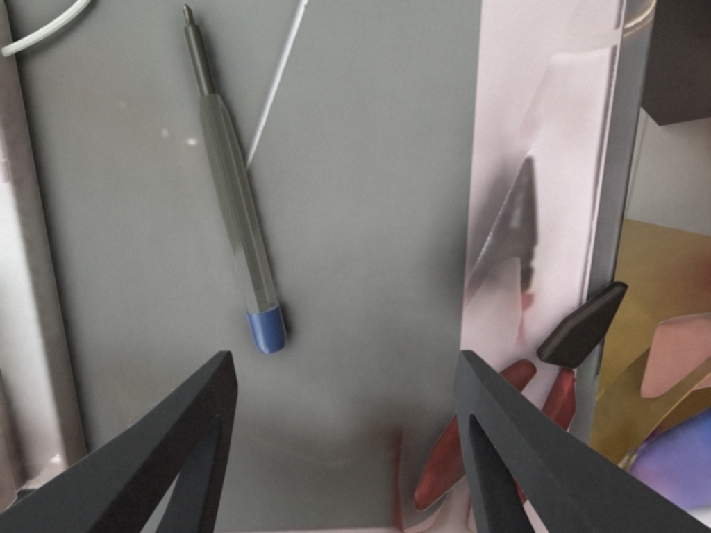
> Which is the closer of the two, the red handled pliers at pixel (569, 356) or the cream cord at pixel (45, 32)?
The cream cord
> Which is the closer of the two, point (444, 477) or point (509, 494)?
Point (509, 494)
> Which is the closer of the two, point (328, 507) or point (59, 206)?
Point (59, 206)
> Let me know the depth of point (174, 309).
17.5 centimeters
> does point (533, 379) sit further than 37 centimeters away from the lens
No
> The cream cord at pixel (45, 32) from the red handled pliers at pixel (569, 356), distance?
22.1 centimeters
